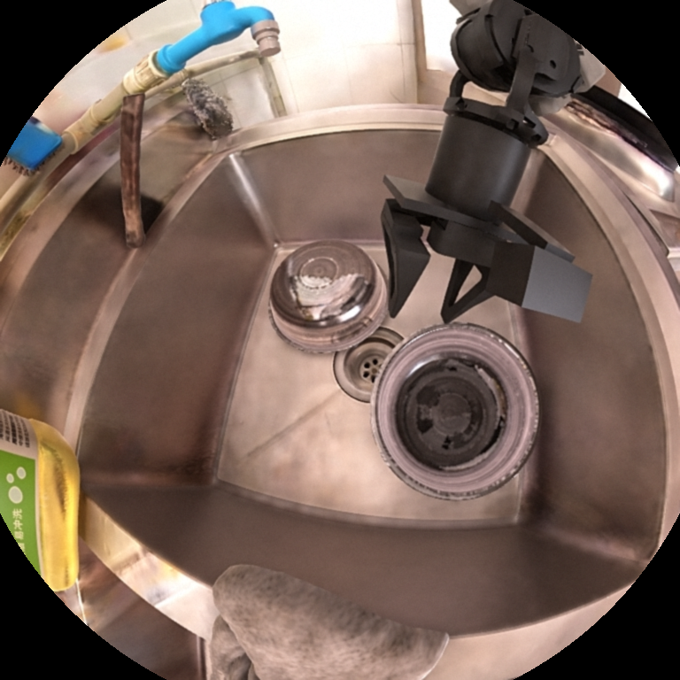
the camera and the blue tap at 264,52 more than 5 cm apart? yes
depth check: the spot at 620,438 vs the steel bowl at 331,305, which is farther The steel bowl at 331,305 is the more distant one.
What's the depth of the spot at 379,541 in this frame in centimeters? Roughly 20.8 cm.
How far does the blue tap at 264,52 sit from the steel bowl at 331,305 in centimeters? Straight line: 29.1 cm.
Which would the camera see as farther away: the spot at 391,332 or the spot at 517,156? The spot at 391,332 is further.
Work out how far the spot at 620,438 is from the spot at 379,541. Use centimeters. They're about 24.2 cm apart.
